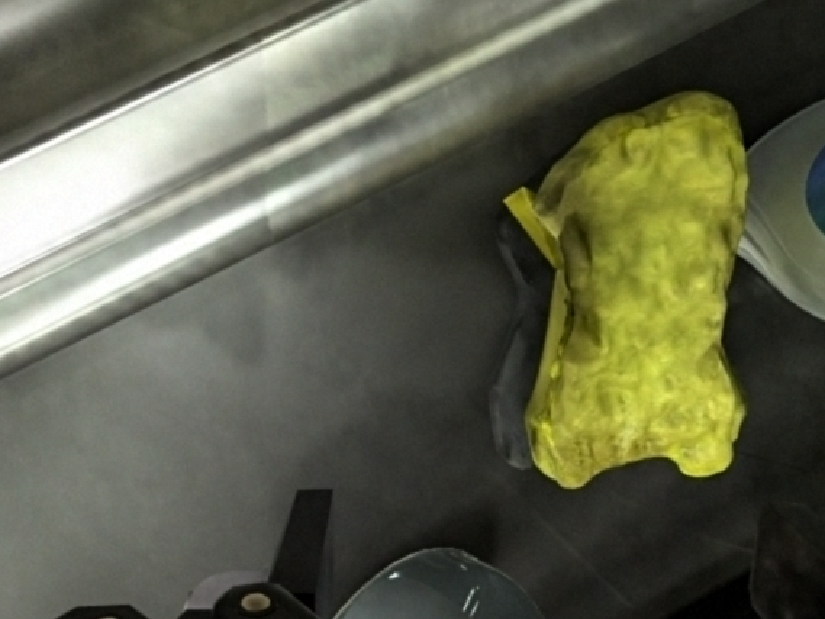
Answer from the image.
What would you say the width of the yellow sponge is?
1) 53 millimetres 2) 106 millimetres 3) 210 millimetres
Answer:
1)
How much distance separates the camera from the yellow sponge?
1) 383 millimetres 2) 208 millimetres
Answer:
2)
